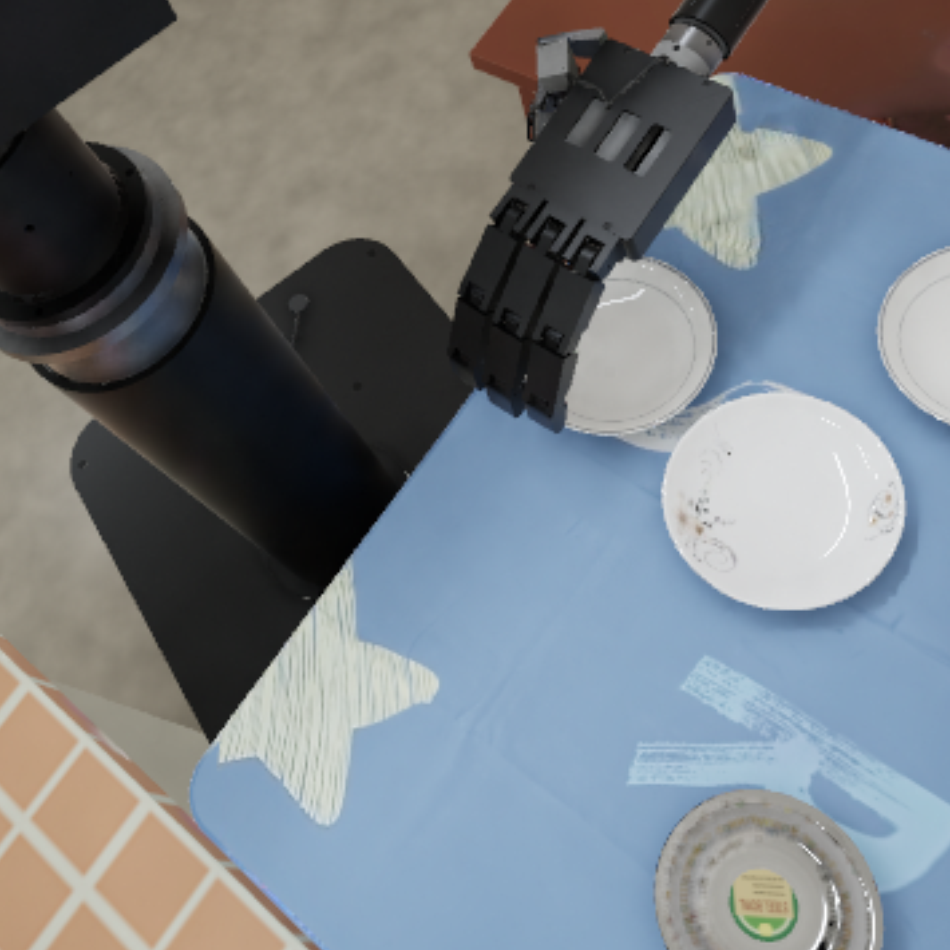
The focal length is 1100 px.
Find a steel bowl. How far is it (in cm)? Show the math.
Location: (796, 932)
Opposite edges: (652, 900), (880, 900)
Apparent size = 880 - 652 = 228 px
True size ~ 14.1 cm
Distance = focal length * true size / apparent size = 1100 * 14.1 / 228 = 68.0 cm
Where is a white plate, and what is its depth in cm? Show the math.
Location: (755, 517)
Opposite edges: (663, 501), (903, 501)
Apparent size = 903 - 663 = 240 px
True size ~ 17.2 cm
Distance = focal length * true size / apparent size = 1100 * 17.2 / 240 = 78.8 cm
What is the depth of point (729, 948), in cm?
74.7
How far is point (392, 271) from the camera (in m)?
1.480
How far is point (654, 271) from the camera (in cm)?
95.9
